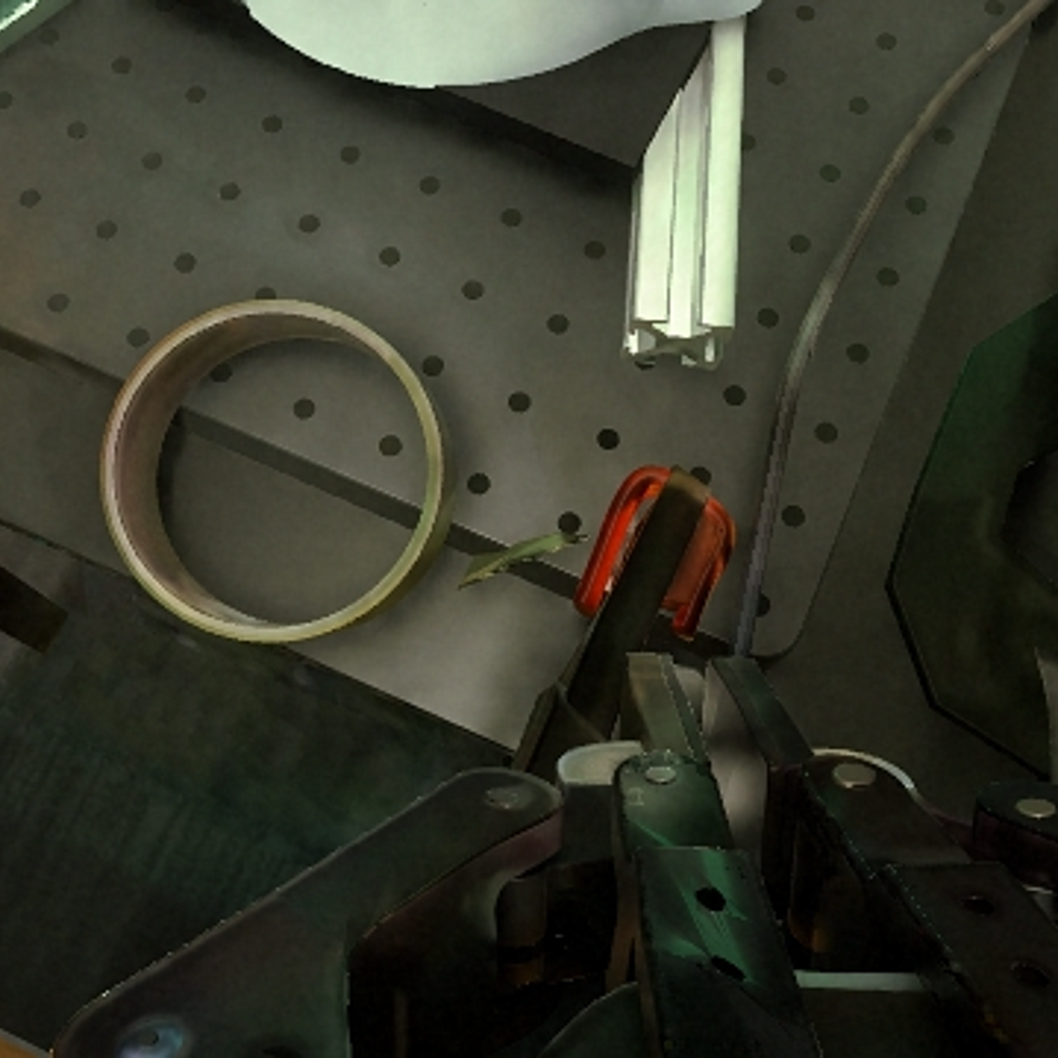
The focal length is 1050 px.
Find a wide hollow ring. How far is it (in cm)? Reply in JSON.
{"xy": [133, 459], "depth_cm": 26.3}
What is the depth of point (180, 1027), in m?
0.08
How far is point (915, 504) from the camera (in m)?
0.28
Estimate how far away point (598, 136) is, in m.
0.27
